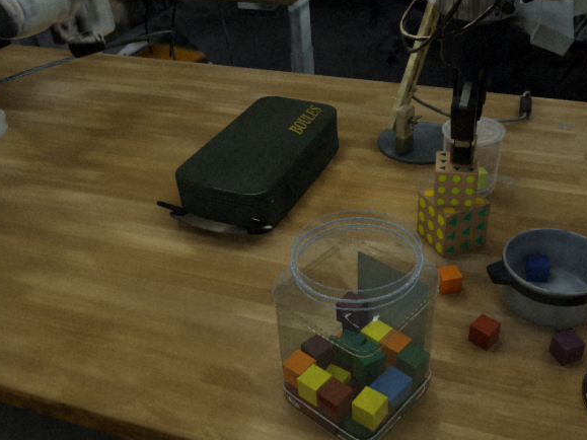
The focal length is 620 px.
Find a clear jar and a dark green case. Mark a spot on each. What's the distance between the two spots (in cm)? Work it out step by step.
Clear jar: pixel (363, 367), depth ≈ 52.6 cm
Dark green case: pixel (280, 167), depth ≈ 89.9 cm
Offset across the image ≈ 24.4 cm
Depth offset = 89.9 − 52.6 = 37.3 cm
Total distance = √(offset across the image² + depth offset²) = √(24.4² + 37.3²) = 44.6 cm
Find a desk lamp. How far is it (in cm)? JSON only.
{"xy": [429, 140], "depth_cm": 107.7}
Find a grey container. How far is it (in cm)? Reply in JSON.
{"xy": [575, 305], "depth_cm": 69.2}
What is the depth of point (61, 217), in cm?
94.3
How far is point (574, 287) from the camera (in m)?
0.775
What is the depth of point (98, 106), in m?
1.257
